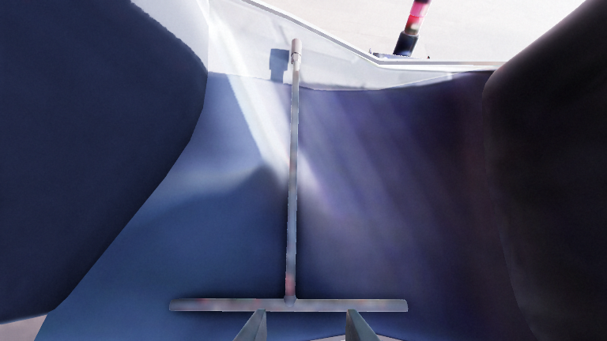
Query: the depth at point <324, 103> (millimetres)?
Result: 268
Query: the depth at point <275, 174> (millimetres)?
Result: 227
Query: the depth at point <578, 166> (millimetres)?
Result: 161
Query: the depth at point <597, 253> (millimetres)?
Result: 146
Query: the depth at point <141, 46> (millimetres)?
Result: 170
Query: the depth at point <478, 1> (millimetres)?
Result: 1315
